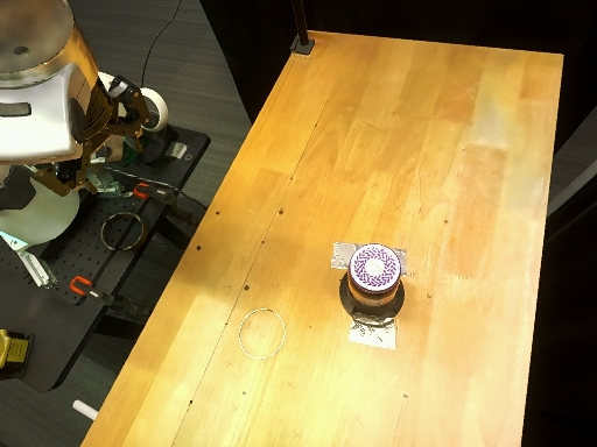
camera range gap pixel <253, 343> over pixel <427, 419> (centimeters) = 8.5
camera range gap pixel <472, 89> over pixel <139, 132> (centimeters) = 28.5
camera range gap pixel <395, 42> over the black holder near <392, 306> (centimeters) = 28.2
camera range gap pixel <79, 426> over pixel <144, 206> (centimeters) = 64.2
pixel <79, 426>–the black holder near <392, 306> distance (centimeters) = 152.8
distance pixel <144, 206> to pixel <139, 132> (centimeters) = 35.1
pixel <472, 89>–pixel <427, 419> distance (centimeters) = 63.3
